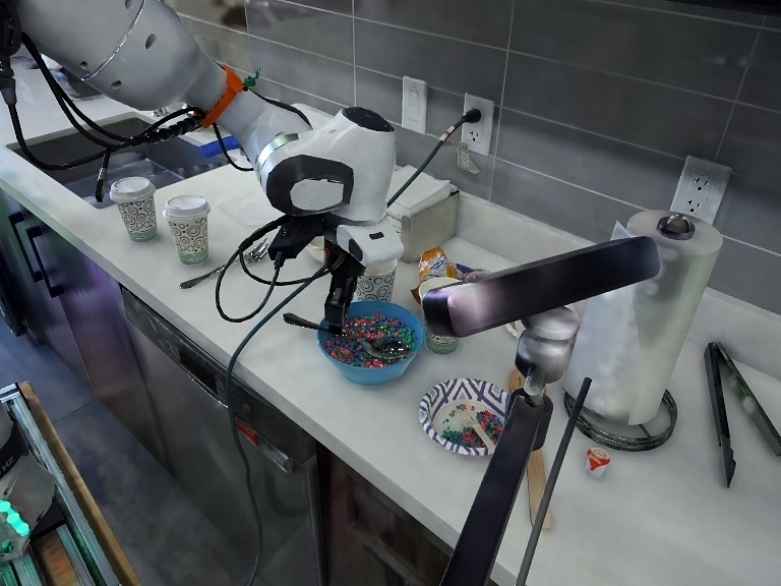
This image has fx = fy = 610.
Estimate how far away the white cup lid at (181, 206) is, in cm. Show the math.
Actual span ≈ 8.7 cm
Endpoints: (163, 209), (209, 204)
Span in pixels = sqrt((209 - 163)^2 + (209 - 204)^2) = 46 px
Depth = focal length * actual span / span in pixels = 610 * 8.7 / 46 = 115.4 cm
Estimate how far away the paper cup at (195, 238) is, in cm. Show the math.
Actual span ≈ 6.8 cm
Endpoints: (173, 239), (208, 238)
Span in pixels = sqrt((208 - 173)^2 + (239 - 238)^2) = 35 px
Depth = focal length * actual span / span in pixels = 610 * 6.8 / 35 = 118.5 cm
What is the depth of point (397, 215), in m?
1.258
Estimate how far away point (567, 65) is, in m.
1.049
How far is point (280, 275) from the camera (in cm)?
124.5
